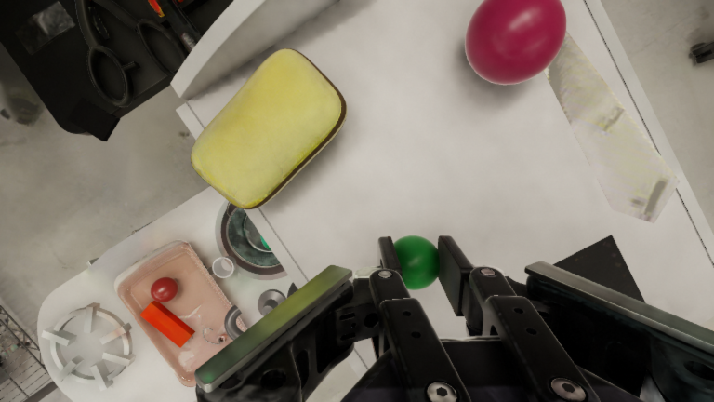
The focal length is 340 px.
Q1. Tell me if the toy tomato seen at (167, 285) is nearer to the camera than 20 cm. Return a boolean.
A1. false

Q2. Say how far the magenta ball seen at (527, 49) is from the orange red block seen at (166, 321). Round it.
A2. about 62 cm

Q3. how far is the scissors seen at (84, 7) from the white curved panel seen at (198, 73) in real life
Round it.
A3. about 23 cm

Q4. Looking at this photo, what's the depth of the orange red block seen at (166, 321)? Round it.
A4. about 56 cm

Q5. Please tell me the depth of the scissors seen at (84, 7) as seen from the camera. Round it.
A5. about 31 cm

Q6. The toy tomato seen at (167, 285) and the surface at (501, 127): distance? Round it.
A6. about 54 cm

